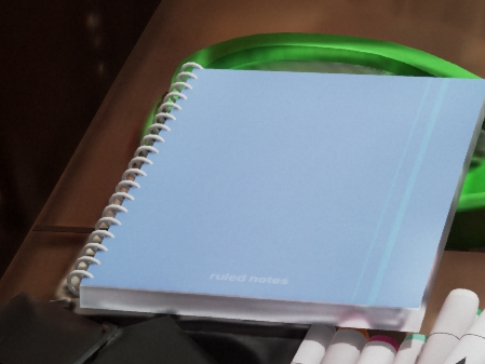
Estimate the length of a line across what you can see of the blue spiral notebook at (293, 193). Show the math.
True size ~ 16.6 cm
Endpoints: (121, 181), (456, 206)
Size in the image = sqrt((456 - 121)**2 + (206 - 181)**2) = 336 px
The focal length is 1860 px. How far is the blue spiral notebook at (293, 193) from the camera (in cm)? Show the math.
Depth = focal length * true size / size in the image = 1860 * 16.6 / 336 = 91.9 cm
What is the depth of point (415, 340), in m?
0.819
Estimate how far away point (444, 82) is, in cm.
97.5
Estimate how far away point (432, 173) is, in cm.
90.1
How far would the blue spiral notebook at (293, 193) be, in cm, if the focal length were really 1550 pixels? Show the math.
Depth = focal length * true size / size in the image = 1550 * 16.6 / 336 = 76.6 cm
